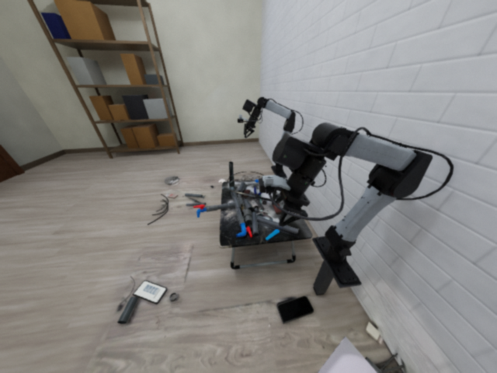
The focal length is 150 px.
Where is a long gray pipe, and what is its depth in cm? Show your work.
Pixel: (267, 221)
Edge pixels: (257, 218), (298, 231)
Apparent span = √((298 - 257)² + (231 - 218)²) = 43 px
Actual span ≈ 21.3 cm
Depth = focal length × actual span / apparent span = 150 × 21.3 / 43 = 74.3 cm
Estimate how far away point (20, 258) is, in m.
0.953
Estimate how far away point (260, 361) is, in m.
0.578
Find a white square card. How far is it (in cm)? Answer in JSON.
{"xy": [151, 288], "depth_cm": 78.8}
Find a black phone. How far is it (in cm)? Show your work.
Pixel: (288, 311)
Edge pixels: (279, 314), (310, 303)
Apparent span = √((310 - 279)² + (314 - 303)²) = 33 px
Actual span ≈ 15.8 cm
Depth = focal length × actual span / apparent span = 150 × 15.8 / 33 = 71.8 cm
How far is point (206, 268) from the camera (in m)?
0.885
